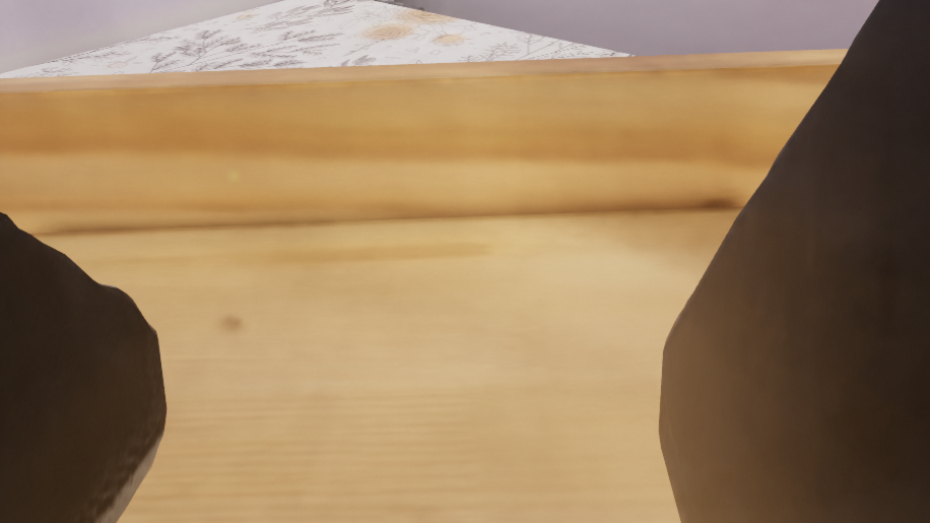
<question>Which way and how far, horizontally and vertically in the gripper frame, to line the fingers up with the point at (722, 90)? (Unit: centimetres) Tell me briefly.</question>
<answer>Move 7.2 cm to the right and 1.9 cm down.</answer>
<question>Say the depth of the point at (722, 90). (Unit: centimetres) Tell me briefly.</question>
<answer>Looks like 27.6 cm.</answer>
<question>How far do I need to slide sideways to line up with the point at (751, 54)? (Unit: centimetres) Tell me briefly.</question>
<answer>8.2 cm to the right, roughly.</answer>
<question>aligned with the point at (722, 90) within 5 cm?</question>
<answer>no</answer>
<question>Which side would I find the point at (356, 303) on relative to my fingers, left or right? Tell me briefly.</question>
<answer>Looks like left.</answer>
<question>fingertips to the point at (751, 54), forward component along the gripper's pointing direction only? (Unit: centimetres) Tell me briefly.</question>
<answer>Around 20.2 cm to go.</answer>
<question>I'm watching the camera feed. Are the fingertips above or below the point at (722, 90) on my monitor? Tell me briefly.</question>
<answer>In the frame, the fingertips are below the point at (722, 90).</answer>
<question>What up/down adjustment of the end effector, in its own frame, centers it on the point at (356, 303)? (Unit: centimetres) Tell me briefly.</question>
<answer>The gripper should go 6.7 cm down.</answer>
